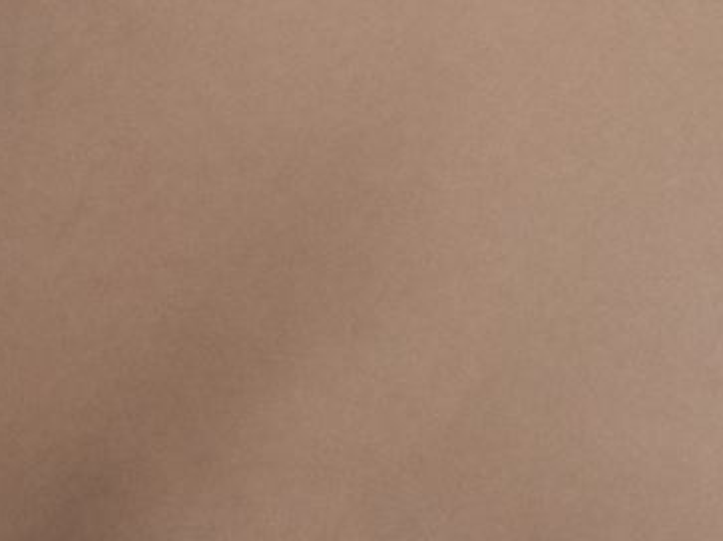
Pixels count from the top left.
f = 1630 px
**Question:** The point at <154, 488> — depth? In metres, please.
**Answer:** Depth: 0.340 metres.

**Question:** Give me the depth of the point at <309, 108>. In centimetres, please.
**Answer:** I'd estimate 32.0 centimetres.

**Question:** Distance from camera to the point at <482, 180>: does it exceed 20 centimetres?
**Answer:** yep

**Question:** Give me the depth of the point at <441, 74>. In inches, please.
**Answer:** The point at <441, 74> sits about 12.9 inches away.

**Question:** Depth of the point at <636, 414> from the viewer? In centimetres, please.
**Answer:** 38.0 centimetres.

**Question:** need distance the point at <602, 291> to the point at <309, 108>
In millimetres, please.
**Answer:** They're about 85 millimetres apart.

